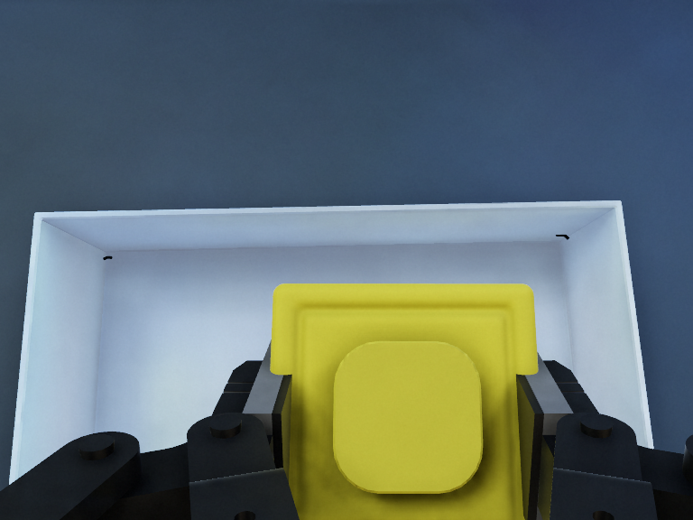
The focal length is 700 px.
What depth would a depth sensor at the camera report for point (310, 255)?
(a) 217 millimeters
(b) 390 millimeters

a

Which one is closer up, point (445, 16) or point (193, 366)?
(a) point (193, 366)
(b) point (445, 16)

a

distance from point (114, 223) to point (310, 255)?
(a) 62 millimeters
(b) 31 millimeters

a

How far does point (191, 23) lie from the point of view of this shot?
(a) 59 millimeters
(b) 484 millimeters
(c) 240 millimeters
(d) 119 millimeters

c

